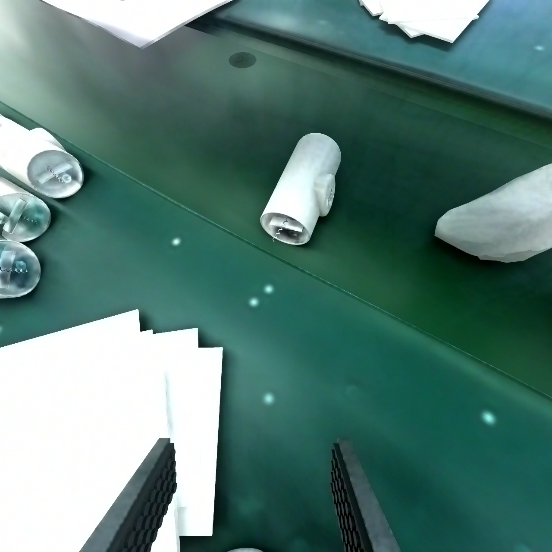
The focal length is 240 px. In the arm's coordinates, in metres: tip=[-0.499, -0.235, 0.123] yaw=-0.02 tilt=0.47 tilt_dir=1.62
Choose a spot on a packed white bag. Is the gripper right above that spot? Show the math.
Packed white bag: at (514, 205)
Where the gripper would land: (266, 422)
Gap right in the picture ≈ 0.160 m
Gap up in the picture ≈ 0.130 m
Picture right, in the arm's axes = (cos(yaw), sin(yaw)) = (cos(-0.02), sin(-0.02)) = (1.000, -0.020)
Picture up, in the arm's axes = (-sin(yaw), cos(yaw)) = (0.020, 1.000)
Move = gap right × picture right + gap up × picture up = 0.160 × (1.000, -0.020) + 0.130 × (0.020, 1.000) = (0.163, 0.127) m
Goal = tip + move = (-0.499, -0.235) + (0.163, 0.127) = (-0.336, -0.108) m
Length of the move = √(0.163² + 0.127²) = 0.207 m
Lined up (within 0.02 m)? 0.207 ≥ 0.02, so no
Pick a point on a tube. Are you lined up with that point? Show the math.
Tube: at (52, 177)
Where the gripper would land: (266, 422)
Gap right in the picture ≈ -0.198 m
Gap up in the picture ≈ 0.200 m
Picture right, in the arm's axes = (cos(yaw), sin(yaw)) = (cos(-0.02), sin(-0.02)) = (1.000, -0.020)
Picture up, in the arm's axes = (-sin(yaw), cos(yaw)) = (0.020, 1.000)
Move = gap right × picture right + gap up × picture up = -0.198 × (1.000, -0.020) + 0.200 × (0.020, 1.000) = (-0.194, 0.204) m
Goal = tip + move = (-0.499, -0.235) + (-0.194, 0.204) = (-0.693, -0.031) m
Length of the move = √((-0.194)² + 0.204²) = 0.282 m
Lined up (within 0.02 m)? 0.282 ≥ 0.02, so no
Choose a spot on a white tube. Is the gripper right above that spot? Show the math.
White tube: at (302, 173)
Where the gripper would land: (266, 422)
Gap right in the picture ≈ 0.029 m
Gap up in the picture ≈ 0.183 m
Picture right, in the arm's axes = (cos(yaw), sin(yaw)) = (cos(-0.02), sin(-0.02)) = (1.000, -0.020)
Picture up, in the arm's axes = (-sin(yaw), cos(yaw)) = (0.020, 1.000)
Move = gap right × picture right + gap up × picture up = 0.029 × (1.000, -0.020) + 0.183 × (0.020, 1.000) = (0.033, 0.182) m
Goal = tip + move = (-0.499, -0.235) + (0.033, 0.182) = (-0.466, -0.053) m
Length of the move = √(0.033² + 0.182²) = 0.185 m
Lined up (within 0.02 m)? 0.185 ≥ 0.02, so no
